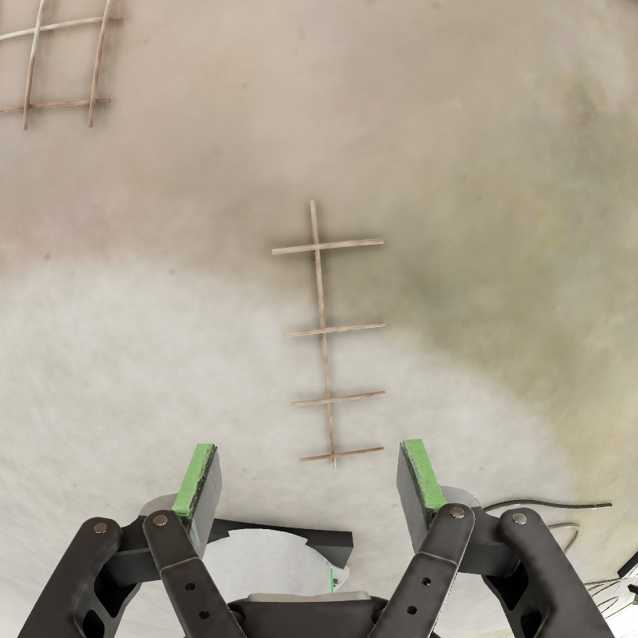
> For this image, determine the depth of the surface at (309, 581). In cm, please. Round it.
31 centimetres
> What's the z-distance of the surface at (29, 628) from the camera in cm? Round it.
5 centimetres
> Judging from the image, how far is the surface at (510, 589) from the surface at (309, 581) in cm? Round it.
28 centimetres
